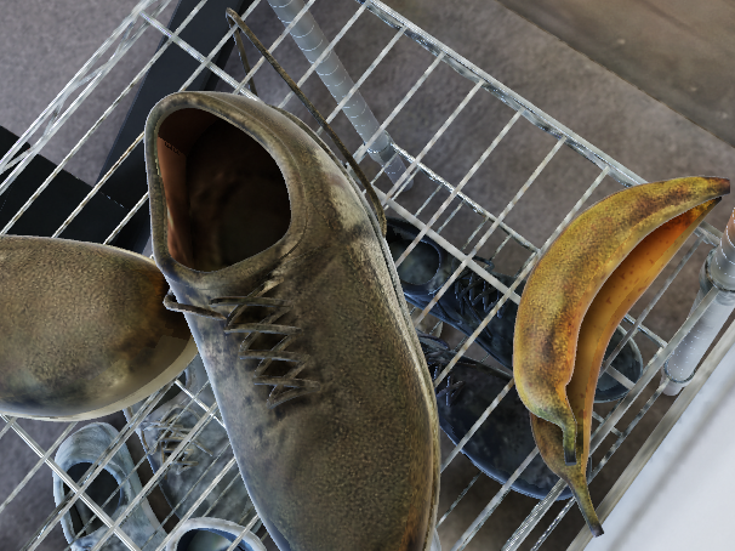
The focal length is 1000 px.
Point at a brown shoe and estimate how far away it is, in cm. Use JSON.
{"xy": [272, 321], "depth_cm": 47.3}
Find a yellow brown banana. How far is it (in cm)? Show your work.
Position in the image: (554, 308)
Edges: (529, 410), (659, 181)
Size in the image = √((659 − 529)² + (410 − 181)²) = 263 px
True size ≈ 13.1 cm
Depth = focal length × true size ÷ size in the image = 1000 × 13.1 ÷ 263 = 49.8 cm
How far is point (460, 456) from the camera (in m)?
1.099
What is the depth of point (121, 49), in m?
0.657
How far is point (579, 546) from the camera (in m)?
0.988
